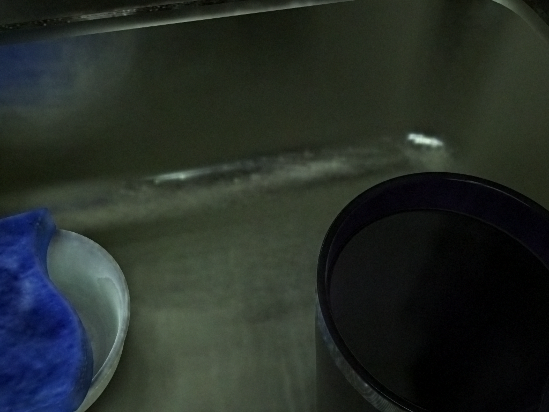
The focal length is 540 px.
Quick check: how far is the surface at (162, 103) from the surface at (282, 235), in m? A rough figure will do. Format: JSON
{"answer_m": 0.12}
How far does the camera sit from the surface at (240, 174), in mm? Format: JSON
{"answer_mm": 389}
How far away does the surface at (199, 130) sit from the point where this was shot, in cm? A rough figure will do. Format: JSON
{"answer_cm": 36}
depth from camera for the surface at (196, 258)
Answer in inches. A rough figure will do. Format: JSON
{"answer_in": 14}
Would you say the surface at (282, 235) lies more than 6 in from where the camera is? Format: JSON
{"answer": true}
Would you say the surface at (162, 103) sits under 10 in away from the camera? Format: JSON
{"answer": false}
